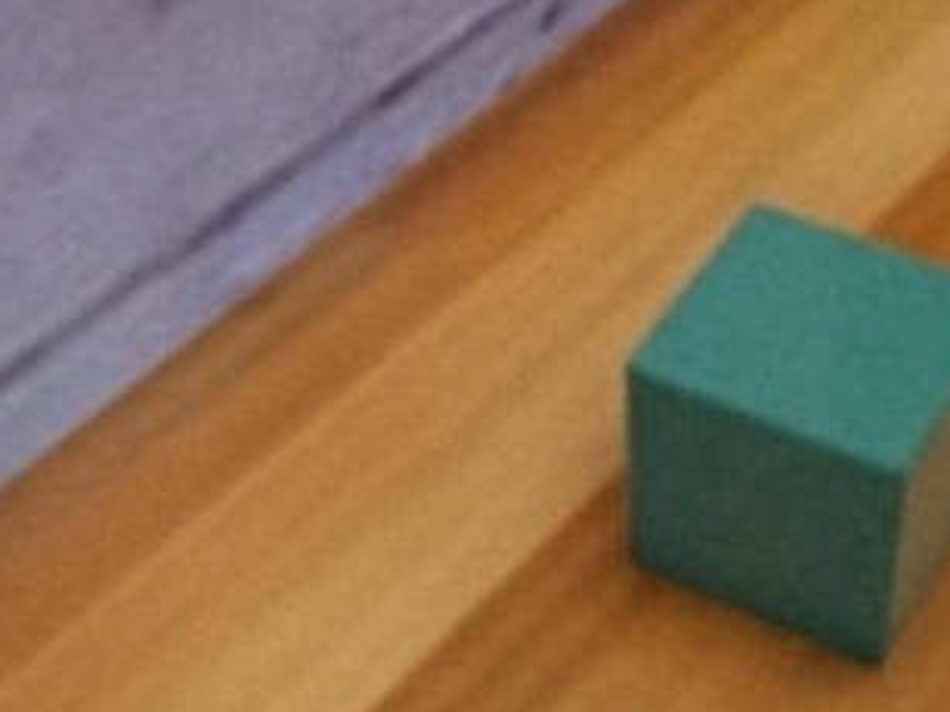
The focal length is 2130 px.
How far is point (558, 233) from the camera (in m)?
0.255
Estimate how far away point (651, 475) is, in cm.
20.6
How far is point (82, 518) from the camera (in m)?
0.227
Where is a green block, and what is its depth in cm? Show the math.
Position in the image: (880, 369)
Endpoints: (729, 606), (884, 244)
Size in the image = √((884 − 729)² + (606 − 244)²) = 394 px
Actual size ≈ 3.9 cm
Depth = focal length × actual size / size in the image = 2130 × 3.9 / 394 = 21.1 cm
